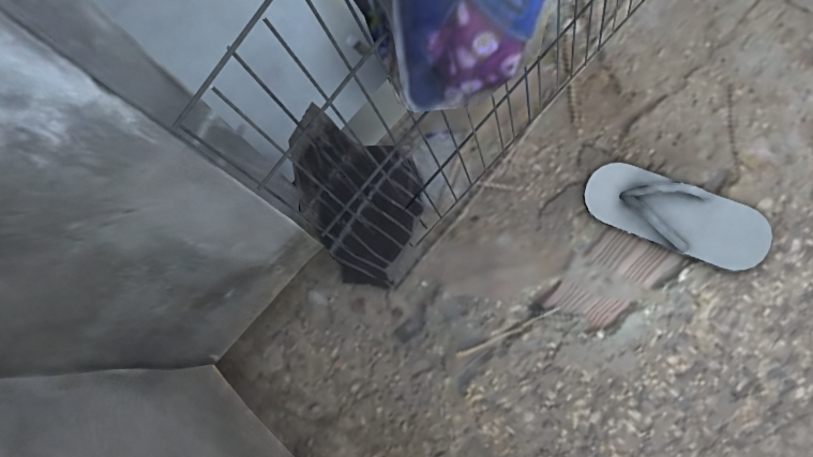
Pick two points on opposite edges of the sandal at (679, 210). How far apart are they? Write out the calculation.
Real size ~ 9.0 cm
Opposite edges: (665, 248), (689, 185)
Size in pixels = sqrt((689 - 665)**2 + (248 - 185)**2) = 67 px
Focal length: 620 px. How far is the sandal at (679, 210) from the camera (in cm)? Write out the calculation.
Distance from the camera = focal length * real size / size in pixels = 620 * 9.0 / 67 = 83.3 cm
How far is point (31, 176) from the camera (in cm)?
38.0
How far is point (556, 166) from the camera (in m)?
0.927
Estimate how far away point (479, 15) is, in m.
0.506
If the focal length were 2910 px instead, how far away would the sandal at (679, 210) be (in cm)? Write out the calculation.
Distance from the camera = focal length * real size / size in pixels = 2910 * 9.0 / 67 = 390.9 cm
